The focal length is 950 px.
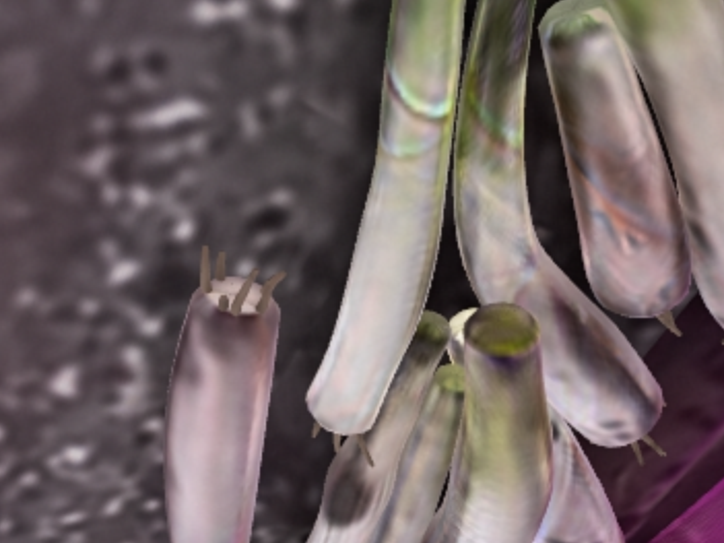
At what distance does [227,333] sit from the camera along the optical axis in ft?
0.273

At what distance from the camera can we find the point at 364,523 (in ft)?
0.428

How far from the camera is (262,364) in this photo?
87 mm

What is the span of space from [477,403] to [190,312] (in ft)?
0.139

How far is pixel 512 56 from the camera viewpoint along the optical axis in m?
0.099

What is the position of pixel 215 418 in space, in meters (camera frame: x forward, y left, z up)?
(0.087, 0.014, -0.013)

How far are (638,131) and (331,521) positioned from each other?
2.55 inches

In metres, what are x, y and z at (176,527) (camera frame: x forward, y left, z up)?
(0.095, 0.019, -0.026)

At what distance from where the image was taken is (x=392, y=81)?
0.097m

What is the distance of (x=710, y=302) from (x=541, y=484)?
3.1cm

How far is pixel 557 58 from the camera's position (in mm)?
101

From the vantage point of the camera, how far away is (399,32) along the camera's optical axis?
95 millimetres

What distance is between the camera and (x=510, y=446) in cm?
11.6
